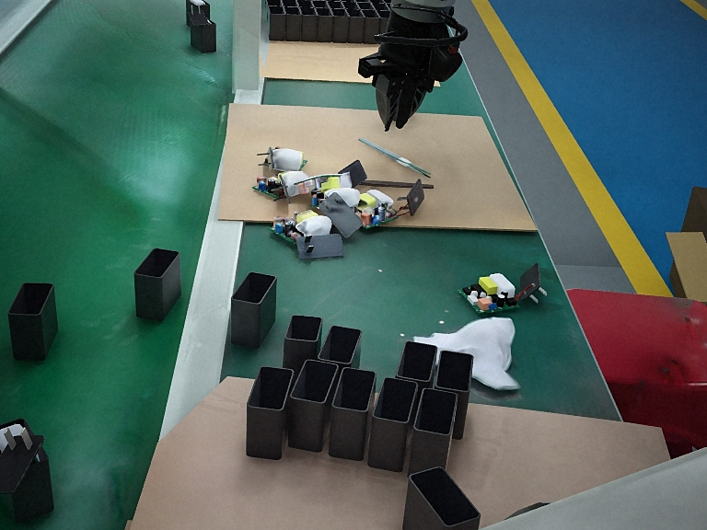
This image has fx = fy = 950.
**What's the depth of the black charger housing at <258, 322> in this frame? Answer in metres. Return JSON.**
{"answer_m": 0.865}

**Ranking the spot at <30, 443> and the spot at <448, 38> by distance from the camera, which comes out farther? Return JSON.**
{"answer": "spot at <448, 38>"}

**Is the filled black housing at <28, 457> or the spot at <701, 374> the nearer one? Return JSON.**
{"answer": "filled black housing at <28, 457>"}

**Estimate the depth separation of the spot at <430, 158> relative to the spot at <393, 41>. Answer in metres. Return JSON.**
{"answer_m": 0.169}

**Camera-to-spot at <274, 195> range? Answer in metres. Return JSON.**
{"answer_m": 1.145}

**What's the depth to the spot at <423, 7>? Answer in metres. Return JSON.**
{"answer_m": 1.134}

**Q: distance between the filled black housing at <28, 457> and the spot at <423, 7>? Answer in metres. Return JSON.**
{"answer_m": 0.724}

**Could you tell me how far apart the spot at <274, 195> and the black charger housing at <258, 322> really are? Answer in metres. Return JSON.**
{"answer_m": 0.312}

